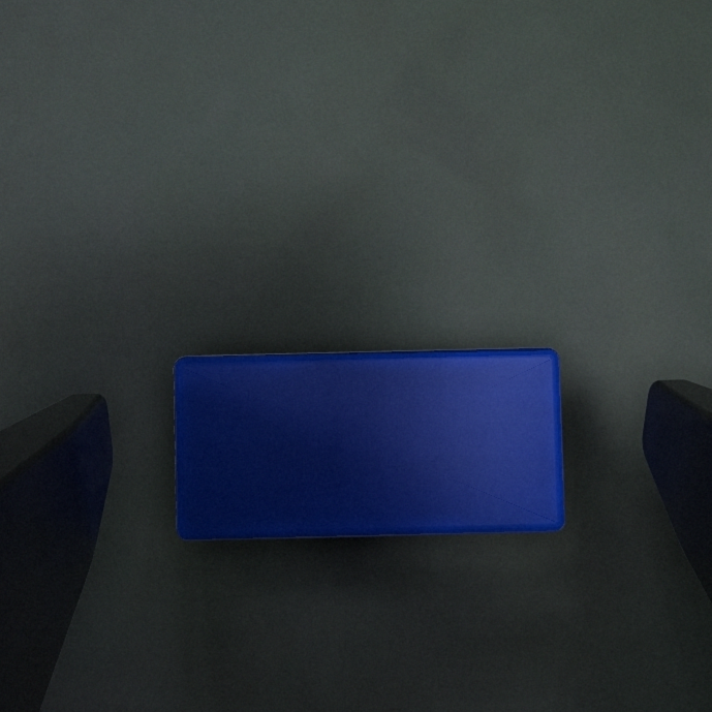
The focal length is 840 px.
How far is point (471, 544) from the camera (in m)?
0.134
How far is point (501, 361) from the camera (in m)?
0.120
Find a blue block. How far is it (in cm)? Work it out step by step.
Position in the image: (344, 409)
Endpoints: (174, 448), (562, 439)
Size in the image = sqrt((562 - 174)^2 + (448 - 439)^2) = 388 px
True size: about 5.5 cm
Depth = focal length * true size / size in the image = 840 * 5.5 / 388 = 11.9 cm
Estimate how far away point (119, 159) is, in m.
0.137
